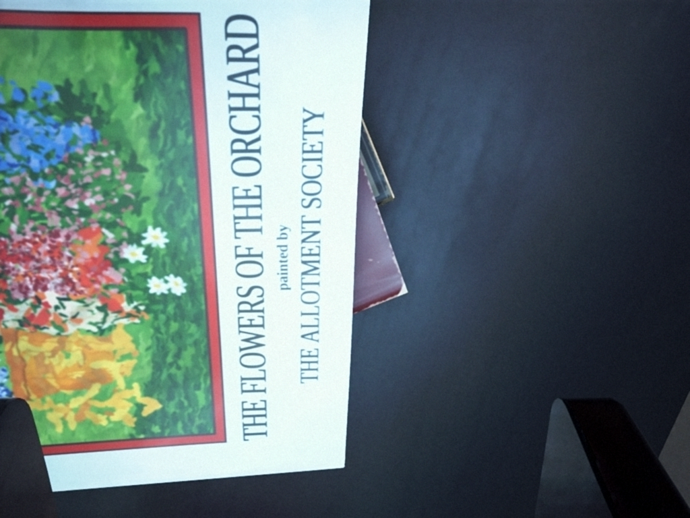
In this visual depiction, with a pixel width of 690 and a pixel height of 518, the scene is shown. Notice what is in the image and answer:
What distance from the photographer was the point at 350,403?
0.22 m

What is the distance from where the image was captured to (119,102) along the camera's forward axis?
12.9cm

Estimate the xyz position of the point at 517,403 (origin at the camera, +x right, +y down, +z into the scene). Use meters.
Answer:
(0.061, 0.051, 0.235)

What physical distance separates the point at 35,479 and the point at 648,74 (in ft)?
0.62

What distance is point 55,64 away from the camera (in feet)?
0.40

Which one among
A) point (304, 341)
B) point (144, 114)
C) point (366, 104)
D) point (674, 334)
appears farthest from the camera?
point (674, 334)

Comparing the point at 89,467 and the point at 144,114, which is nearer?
the point at 144,114

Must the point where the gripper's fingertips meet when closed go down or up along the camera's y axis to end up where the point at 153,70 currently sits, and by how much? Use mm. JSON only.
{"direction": "up", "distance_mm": 57}

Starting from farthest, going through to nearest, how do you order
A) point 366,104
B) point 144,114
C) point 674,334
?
point 674,334
point 366,104
point 144,114

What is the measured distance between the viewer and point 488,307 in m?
0.22

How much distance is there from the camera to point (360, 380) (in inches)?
8.68

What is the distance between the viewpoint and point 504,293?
216 mm

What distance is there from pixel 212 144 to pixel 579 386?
164 millimetres

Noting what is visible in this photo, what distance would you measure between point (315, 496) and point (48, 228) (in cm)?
14.2

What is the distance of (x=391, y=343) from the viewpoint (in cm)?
21.7

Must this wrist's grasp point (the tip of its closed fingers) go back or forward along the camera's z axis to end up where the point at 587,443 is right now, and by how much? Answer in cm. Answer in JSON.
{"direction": "back", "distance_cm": 1.6}

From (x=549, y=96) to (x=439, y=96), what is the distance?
33mm

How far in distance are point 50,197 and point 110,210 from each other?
1.2 centimetres

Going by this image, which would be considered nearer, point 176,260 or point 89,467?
point 176,260

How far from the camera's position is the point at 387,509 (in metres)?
0.24

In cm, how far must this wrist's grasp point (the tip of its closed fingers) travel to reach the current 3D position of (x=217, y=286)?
8.1

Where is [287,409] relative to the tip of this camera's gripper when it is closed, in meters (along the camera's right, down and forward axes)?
(-0.009, 0.017, 0.093)

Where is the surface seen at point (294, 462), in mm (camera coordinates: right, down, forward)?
(-14, 55, 179)

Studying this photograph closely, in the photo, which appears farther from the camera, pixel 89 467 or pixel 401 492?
pixel 401 492

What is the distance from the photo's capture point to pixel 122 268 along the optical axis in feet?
0.49

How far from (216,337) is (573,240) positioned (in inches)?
4.67

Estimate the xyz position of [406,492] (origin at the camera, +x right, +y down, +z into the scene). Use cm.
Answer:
(2.3, 8.5, 24.3)
